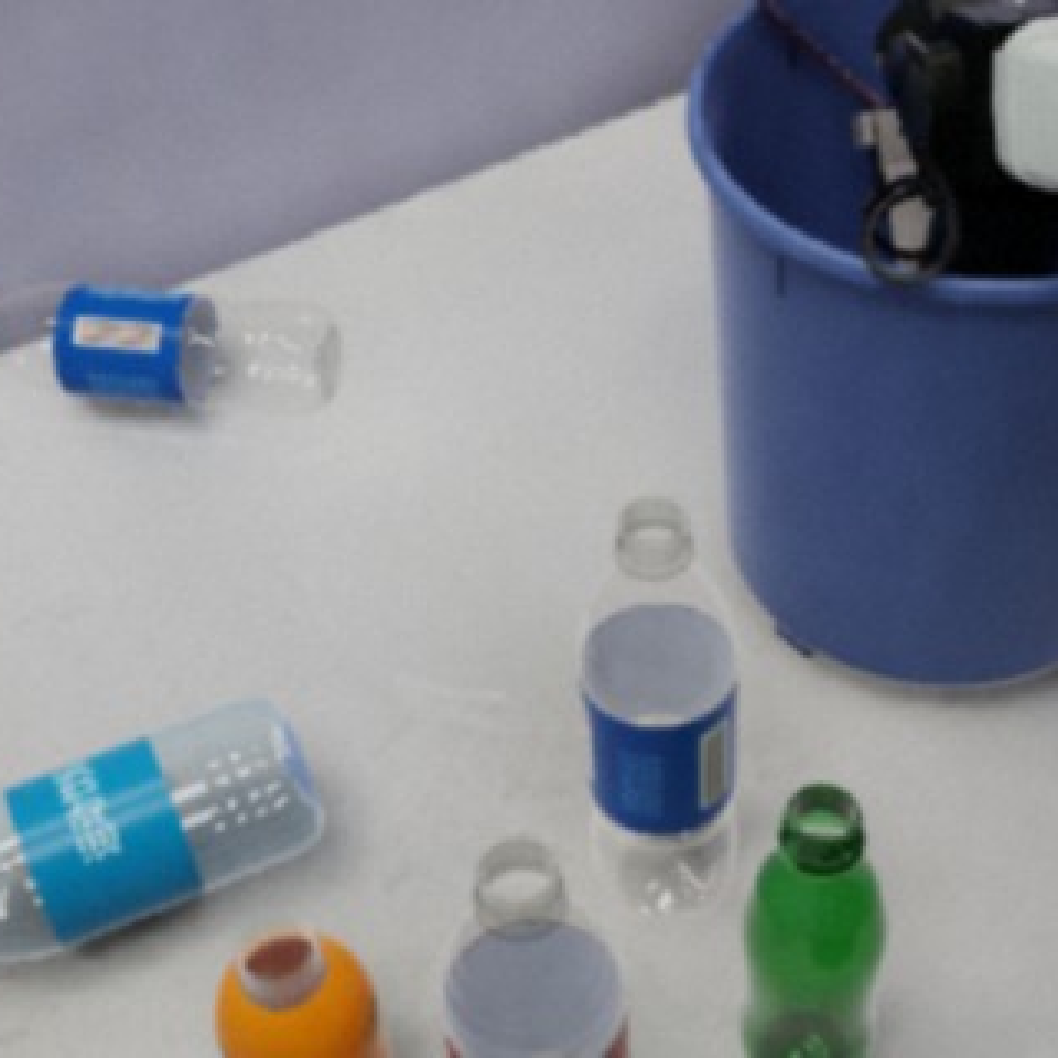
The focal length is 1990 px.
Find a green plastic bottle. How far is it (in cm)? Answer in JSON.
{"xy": [814, 930], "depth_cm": 71.7}
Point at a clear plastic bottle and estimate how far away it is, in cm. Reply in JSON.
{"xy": [527, 990], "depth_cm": 64.2}
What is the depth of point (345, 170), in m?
1.23
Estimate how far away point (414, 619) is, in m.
1.00
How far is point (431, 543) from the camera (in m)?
1.04
